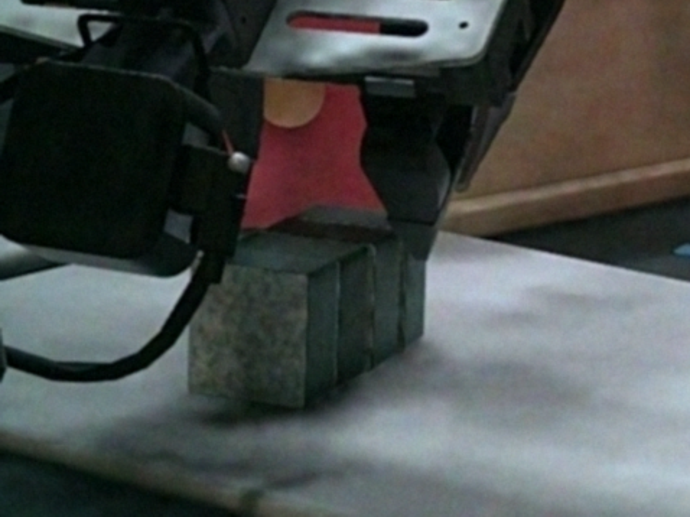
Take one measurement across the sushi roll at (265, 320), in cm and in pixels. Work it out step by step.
Actual size ≈ 4.2 cm
Opposite edges: (255, 402), (275, 252)
Apparent size = sqrt((275 - 255)^2 + (402 - 252)^2) = 151 px
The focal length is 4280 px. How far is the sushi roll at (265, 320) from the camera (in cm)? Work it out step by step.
Distance = focal length * actual size / apparent size = 4280 * 4.2 / 151 = 119.0 cm
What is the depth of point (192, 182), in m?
1.06
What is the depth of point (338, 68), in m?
1.11
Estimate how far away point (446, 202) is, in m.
1.19
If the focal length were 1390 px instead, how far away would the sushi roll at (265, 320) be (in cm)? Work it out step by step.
Distance = focal length * actual size / apparent size = 1390 * 4.2 / 151 = 38.7 cm
